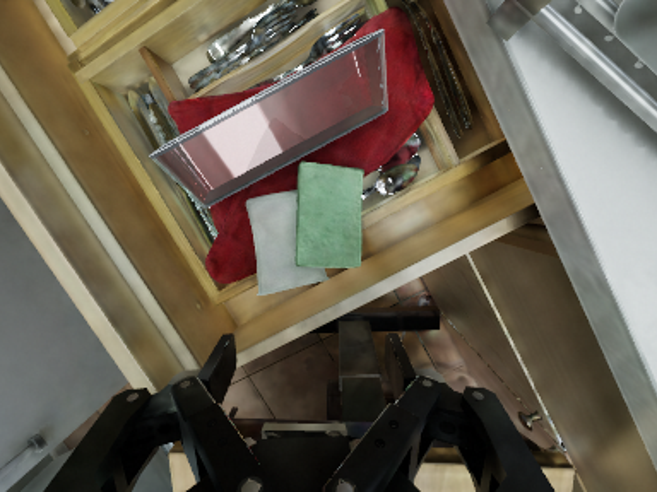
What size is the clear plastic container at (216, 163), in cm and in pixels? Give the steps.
Actual span ~ 20.7 cm
Edge pixels: (176, 181), (386, 68)
Span in the image = sqrt((386 - 176)**2 + (181 - 68)**2) = 238 px
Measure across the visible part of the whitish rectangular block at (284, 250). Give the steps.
Actual span ~ 10.3 cm
Edge pixels: (271, 194), (293, 288)
Span in the image = sqrt((293 - 271)**2 + (288 - 194)**2) = 97 px
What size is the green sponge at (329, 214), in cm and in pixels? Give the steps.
Actual span ~ 10.9 cm
Edge pixels: (328, 268), (331, 164)
Span in the image = sqrt((331 - 328)**2 + (268 - 164)**2) = 104 px
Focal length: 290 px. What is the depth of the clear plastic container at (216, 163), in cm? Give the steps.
Distance = focal length * actual span / span in the image = 290 * 20.7 / 238 = 25.2 cm
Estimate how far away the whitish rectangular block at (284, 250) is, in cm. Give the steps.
Distance = focal length * actual span / span in the image = 290 * 10.3 / 97 = 30.8 cm
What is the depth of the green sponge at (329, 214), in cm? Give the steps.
Distance = focal length * actual span / span in the image = 290 * 10.9 / 104 = 30.4 cm
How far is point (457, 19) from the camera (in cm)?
18.1
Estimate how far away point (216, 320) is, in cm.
37.0
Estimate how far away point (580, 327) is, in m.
0.249
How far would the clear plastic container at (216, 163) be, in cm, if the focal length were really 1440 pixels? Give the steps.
Distance = focal length * actual span / span in the image = 1440 * 20.7 / 238 = 125.2 cm
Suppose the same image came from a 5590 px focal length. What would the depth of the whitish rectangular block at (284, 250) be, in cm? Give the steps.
Distance = focal length * actual span / span in the image = 5590 * 10.3 / 97 = 593.6 cm
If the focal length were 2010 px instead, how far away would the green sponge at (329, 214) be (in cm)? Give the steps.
Distance = focal length * actual span / span in the image = 2010 * 10.9 / 104 = 210.7 cm
